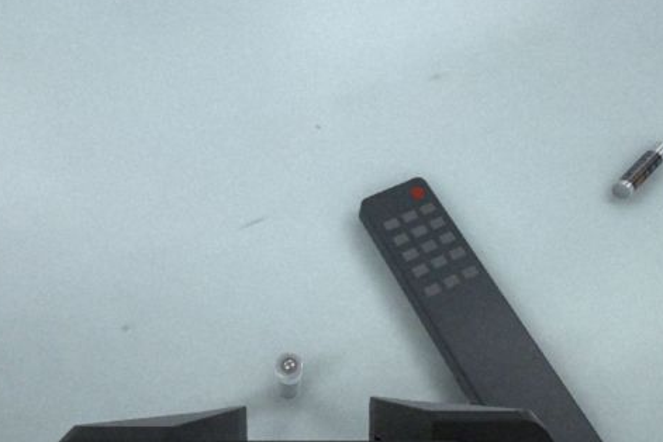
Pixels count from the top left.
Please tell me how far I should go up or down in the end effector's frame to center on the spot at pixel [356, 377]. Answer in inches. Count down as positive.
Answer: 0.7
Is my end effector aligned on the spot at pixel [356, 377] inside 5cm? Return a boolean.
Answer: True
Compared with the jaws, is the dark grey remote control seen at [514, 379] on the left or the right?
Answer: right
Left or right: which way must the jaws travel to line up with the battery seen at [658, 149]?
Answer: right
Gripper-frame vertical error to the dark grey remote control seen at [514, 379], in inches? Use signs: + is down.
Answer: 0.6
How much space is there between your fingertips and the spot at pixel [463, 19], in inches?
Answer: 11.5
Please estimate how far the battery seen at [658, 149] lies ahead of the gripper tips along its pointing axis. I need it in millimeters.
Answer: 150
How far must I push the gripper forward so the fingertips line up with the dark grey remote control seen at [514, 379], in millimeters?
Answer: 71
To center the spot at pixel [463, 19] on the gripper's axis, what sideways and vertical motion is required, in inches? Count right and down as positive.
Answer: 3.8, -6.8
